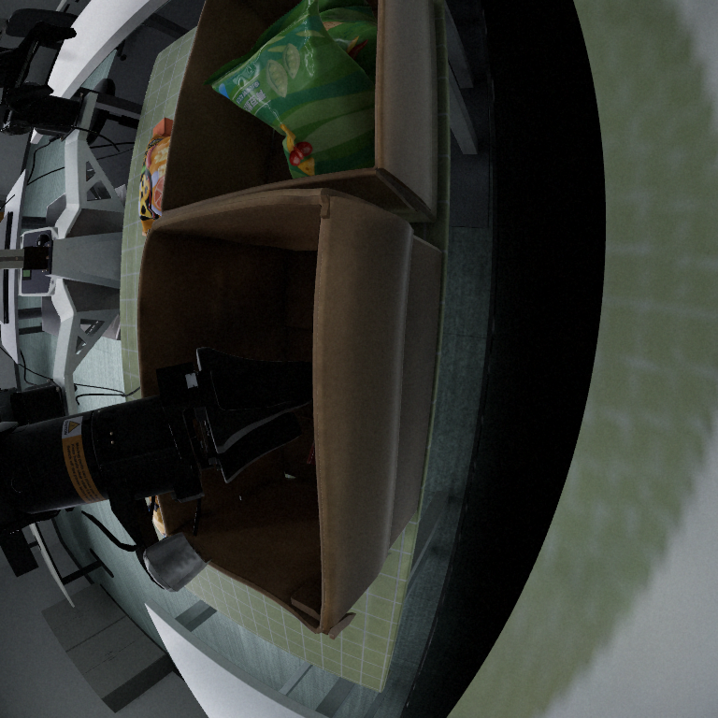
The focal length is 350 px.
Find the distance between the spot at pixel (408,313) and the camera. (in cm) 24.7
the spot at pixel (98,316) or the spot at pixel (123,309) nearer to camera spot at pixel (123,309)
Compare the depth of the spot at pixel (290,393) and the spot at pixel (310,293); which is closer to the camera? spot at pixel (290,393)
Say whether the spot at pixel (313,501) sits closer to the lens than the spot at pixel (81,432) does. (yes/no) No
